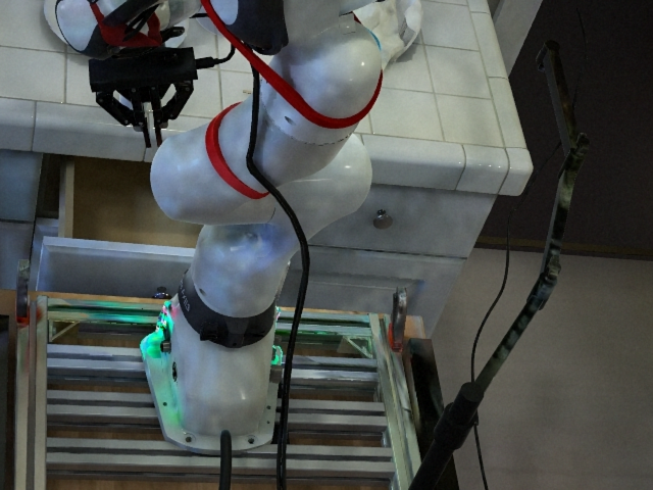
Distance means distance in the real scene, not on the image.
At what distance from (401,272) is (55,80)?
2.096ft

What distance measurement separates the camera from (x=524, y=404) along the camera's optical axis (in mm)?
3080

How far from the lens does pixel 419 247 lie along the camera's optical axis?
228.9cm

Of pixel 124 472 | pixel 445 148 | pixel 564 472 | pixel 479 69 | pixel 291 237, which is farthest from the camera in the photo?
pixel 564 472

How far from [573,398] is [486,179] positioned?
108.8 centimetres

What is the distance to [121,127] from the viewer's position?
201.9 centimetres

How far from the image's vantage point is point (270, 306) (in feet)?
5.878

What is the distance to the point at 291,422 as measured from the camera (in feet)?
6.101

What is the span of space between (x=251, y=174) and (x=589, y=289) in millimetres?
1949

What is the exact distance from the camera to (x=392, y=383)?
6.409ft

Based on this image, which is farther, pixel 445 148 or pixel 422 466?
pixel 445 148

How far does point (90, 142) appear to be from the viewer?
202.6 cm

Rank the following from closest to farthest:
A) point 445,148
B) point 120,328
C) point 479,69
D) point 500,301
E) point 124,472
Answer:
point 124,472
point 120,328
point 445,148
point 479,69
point 500,301

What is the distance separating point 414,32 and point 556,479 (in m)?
1.140

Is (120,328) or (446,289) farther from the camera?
(446,289)

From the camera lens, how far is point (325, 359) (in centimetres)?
193.8

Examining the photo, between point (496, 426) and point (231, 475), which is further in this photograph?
point (496, 426)

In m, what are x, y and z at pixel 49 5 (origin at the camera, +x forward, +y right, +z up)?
(2.111, -0.402, 0.347)

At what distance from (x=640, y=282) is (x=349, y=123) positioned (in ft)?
6.910

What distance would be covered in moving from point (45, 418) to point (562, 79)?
883mm

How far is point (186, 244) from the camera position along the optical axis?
216.3 centimetres

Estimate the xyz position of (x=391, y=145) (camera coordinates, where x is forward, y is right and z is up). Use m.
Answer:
(2.120, 0.094, 0.145)

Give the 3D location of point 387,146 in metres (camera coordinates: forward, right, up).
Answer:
(2.117, 0.088, 0.143)
